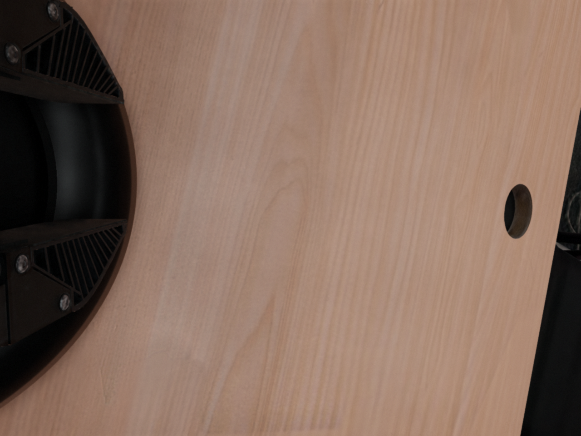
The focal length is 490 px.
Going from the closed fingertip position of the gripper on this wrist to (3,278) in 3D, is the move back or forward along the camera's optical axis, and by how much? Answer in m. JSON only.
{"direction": "back", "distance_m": 0.070}

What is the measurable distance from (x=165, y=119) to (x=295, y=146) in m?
0.080

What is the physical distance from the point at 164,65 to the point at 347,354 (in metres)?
0.211

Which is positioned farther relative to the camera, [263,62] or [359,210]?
[359,210]

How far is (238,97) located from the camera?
25.7 cm

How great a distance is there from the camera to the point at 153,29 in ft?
0.742

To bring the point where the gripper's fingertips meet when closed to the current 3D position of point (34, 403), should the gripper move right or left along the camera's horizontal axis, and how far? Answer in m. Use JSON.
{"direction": "left", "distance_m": 0.035}

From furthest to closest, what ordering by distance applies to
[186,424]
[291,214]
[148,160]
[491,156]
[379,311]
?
1. [491,156]
2. [379,311]
3. [291,214]
4. [186,424]
5. [148,160]

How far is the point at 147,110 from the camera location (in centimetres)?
22.8

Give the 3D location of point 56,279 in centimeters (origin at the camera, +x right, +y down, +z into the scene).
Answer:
(-6.8, 1.8, 14.3)

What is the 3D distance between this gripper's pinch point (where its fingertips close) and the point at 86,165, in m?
0.007

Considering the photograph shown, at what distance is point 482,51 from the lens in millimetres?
388

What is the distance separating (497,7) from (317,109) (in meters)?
0.213

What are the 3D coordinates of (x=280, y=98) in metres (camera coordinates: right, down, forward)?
(-0.006, -0.067, 0.273)

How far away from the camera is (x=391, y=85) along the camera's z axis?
32.7cm

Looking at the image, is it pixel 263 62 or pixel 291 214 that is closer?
pixel 263 62

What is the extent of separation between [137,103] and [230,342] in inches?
5.25

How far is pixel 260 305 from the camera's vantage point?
0.277 meters

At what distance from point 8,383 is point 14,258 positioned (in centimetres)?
9.3

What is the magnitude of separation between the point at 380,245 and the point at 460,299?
113mm

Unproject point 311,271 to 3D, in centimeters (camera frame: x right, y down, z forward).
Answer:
(1.3, 3.3, 29.9)

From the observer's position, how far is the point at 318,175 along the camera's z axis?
295mm

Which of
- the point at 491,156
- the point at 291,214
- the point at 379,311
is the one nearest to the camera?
the point at 291,214

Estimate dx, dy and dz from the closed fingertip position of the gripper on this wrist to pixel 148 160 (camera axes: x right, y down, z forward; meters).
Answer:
(0.008, -0.011, 0.039)

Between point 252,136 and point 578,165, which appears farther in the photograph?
point 578,165

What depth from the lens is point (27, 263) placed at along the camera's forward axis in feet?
0.420

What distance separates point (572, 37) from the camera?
478 millimetres
